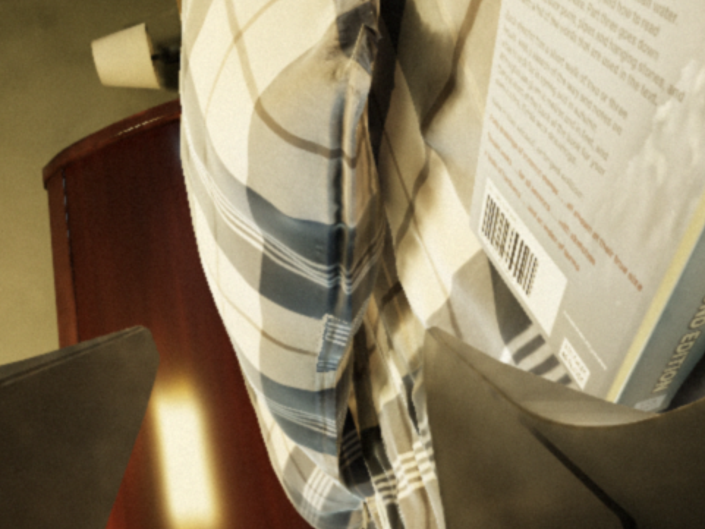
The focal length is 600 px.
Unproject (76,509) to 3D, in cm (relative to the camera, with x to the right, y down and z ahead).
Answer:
(-4.6, 4.1, 9.9)

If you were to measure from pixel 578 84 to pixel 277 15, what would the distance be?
27.6cm

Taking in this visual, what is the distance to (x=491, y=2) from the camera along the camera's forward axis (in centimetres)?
26.1

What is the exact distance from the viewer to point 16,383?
0.081 metres

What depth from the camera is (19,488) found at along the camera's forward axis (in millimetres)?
82

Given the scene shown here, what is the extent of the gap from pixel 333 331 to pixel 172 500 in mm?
1036

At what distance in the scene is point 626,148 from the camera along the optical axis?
0.151 metres

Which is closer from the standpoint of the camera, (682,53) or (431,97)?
(682,53)

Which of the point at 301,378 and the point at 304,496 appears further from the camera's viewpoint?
the point at 304,496

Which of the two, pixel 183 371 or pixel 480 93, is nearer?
pixel 480 93

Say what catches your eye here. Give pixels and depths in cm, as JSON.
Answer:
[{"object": "checkered pillow", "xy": [277, 141], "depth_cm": 36.5}]

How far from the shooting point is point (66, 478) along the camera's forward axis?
0.312 feet

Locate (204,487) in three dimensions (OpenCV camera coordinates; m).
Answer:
(-0.342, 0.515, 1.380)

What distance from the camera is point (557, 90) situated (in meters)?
0.176

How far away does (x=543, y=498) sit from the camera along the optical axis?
0.056 metres

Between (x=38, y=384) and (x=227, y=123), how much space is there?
354 mm

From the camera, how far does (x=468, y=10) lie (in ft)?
0.926

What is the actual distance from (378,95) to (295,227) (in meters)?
0.123
